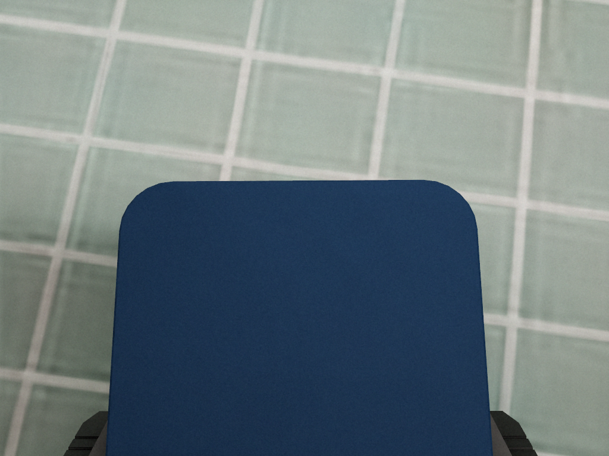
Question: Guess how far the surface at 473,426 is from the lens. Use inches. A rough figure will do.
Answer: Roughly 5 inches

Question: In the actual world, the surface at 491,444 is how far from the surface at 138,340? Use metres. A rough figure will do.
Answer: Roughly 0.06 metres

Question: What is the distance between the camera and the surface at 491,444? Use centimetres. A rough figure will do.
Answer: Roughly 12 centimetres

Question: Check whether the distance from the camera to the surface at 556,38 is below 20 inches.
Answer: Yes

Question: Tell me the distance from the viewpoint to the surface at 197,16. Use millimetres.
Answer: Roughly 252 millimetres

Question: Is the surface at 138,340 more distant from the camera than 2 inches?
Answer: Yes

